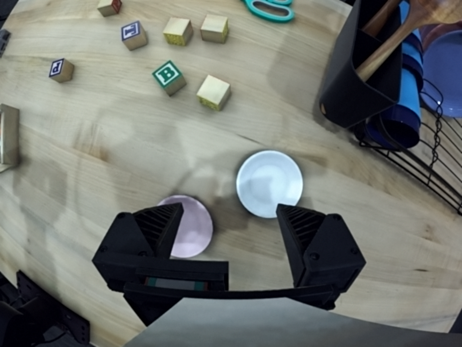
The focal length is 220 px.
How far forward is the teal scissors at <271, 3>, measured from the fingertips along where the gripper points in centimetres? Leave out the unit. 19.3
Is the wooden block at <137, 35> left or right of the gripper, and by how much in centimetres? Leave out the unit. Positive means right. -12.9
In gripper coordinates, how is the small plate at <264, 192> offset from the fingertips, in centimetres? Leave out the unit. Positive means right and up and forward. (4.1, -2.5, 5.1)
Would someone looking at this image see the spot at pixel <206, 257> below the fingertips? yes
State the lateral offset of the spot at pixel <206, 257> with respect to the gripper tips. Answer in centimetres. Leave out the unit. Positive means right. -3.0
